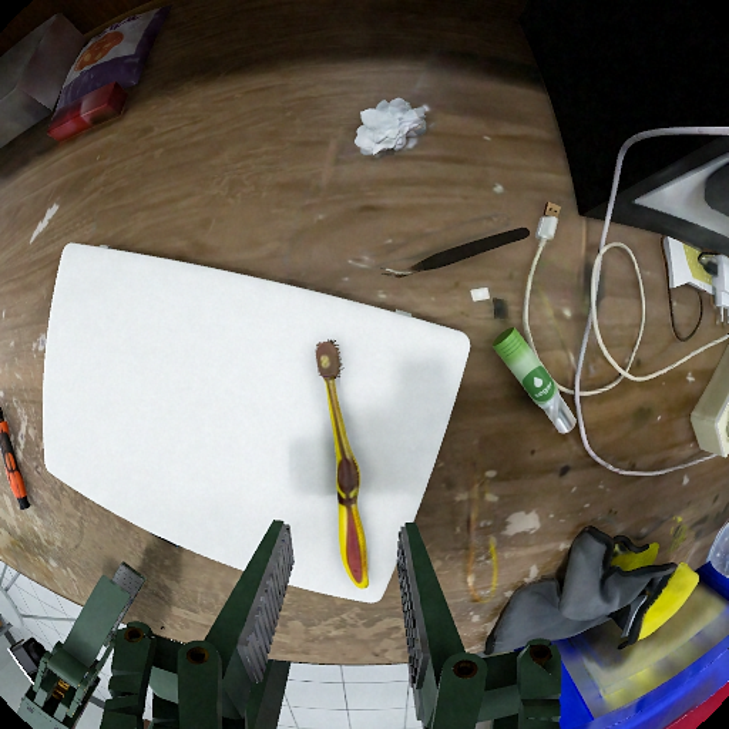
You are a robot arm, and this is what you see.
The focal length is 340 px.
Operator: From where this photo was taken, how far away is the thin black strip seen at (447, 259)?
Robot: roughly 20.7 centimeters
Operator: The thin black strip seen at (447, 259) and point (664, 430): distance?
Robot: roughly 25.4 centimeters
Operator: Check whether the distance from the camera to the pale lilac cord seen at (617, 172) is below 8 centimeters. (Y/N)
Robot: N
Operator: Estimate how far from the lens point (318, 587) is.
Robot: roughly 19.6 centimeters
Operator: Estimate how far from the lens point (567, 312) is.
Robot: roughly 21.4 centimeters
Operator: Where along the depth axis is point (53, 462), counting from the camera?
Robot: roughly 19.0 centimeters
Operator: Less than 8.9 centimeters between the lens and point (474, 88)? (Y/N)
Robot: N
